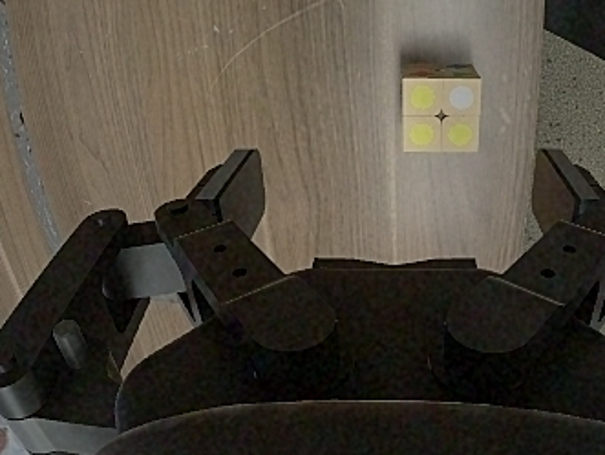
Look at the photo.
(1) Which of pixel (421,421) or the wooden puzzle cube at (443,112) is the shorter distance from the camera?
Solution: pixel (421,421)
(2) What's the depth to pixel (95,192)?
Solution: about 43.9 cm
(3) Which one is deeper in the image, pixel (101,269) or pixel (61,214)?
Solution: pixel (61,214)
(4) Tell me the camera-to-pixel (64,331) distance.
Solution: about 7.8 cm
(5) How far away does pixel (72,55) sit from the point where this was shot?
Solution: about 37.5 cm
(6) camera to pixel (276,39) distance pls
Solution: about 33.5 cm
